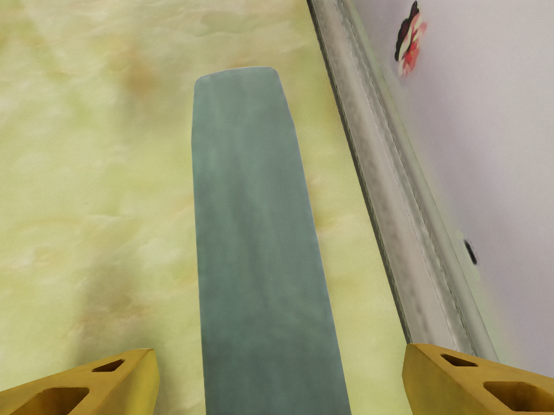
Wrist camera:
closest between the spot at (549,250) and the spot at (221,85): The spot at (221,85)
the spot at (65,279) distance from viewpoint: 13.8cm
camera-to-spot at (438,292) distance: 20.0cm
the blue green block seen at (256,147) camera range: 9.1cm
the spot at (428,162) depth: 23.7cm
